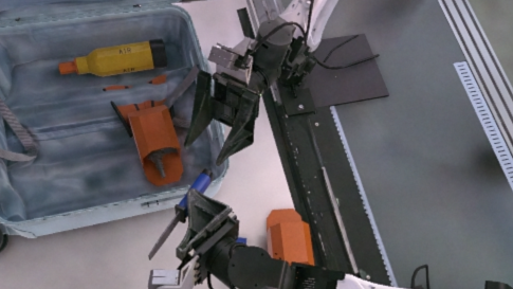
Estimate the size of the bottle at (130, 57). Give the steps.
Actual size ≈ 18.2 cm
Edge pixels: (77, 65), (165, 52)
Size in the image = √((165 - 77)² + (65 - 52)²) = 89 px
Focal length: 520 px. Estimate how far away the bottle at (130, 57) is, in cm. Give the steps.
Depth = focal length · actual size / size in the image = 520 · 18.2 / 89 = 106.3 cm
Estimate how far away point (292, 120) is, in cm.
118.1
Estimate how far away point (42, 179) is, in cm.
101.3
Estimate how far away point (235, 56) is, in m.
0.783
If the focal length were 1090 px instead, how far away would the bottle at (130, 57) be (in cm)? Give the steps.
Depth = focal length · actual size / size in the image = 1090 · 18.2 / 89 = 222.9 cm
